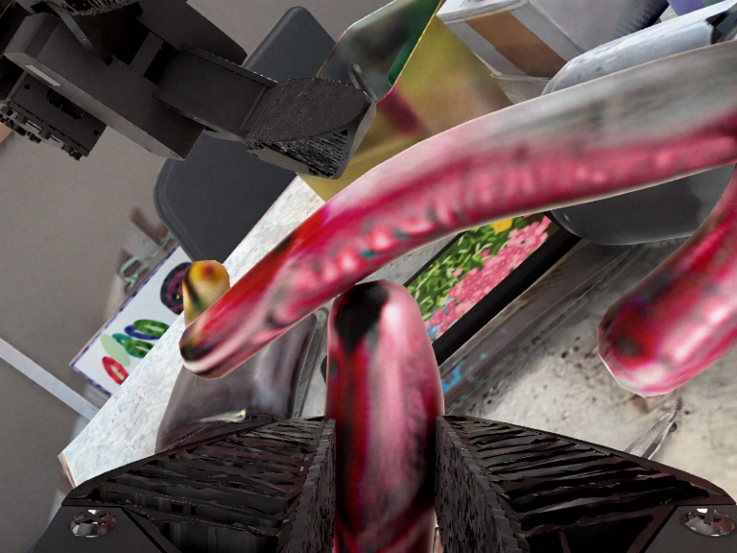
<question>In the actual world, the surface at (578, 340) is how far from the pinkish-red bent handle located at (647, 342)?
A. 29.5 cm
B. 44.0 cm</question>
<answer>A.</answer>
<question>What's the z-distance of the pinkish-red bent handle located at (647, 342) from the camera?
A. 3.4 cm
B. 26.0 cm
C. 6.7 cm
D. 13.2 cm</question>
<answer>D.</answer>
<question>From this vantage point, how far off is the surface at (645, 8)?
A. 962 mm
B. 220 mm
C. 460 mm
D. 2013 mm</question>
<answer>C.</answer>
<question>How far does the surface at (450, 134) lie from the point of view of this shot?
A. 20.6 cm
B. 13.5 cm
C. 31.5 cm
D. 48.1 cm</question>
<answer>B.</answer>
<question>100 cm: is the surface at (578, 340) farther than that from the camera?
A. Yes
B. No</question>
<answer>B.</answer>
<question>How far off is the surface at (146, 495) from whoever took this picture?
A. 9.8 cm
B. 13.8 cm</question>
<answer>A.</answer>
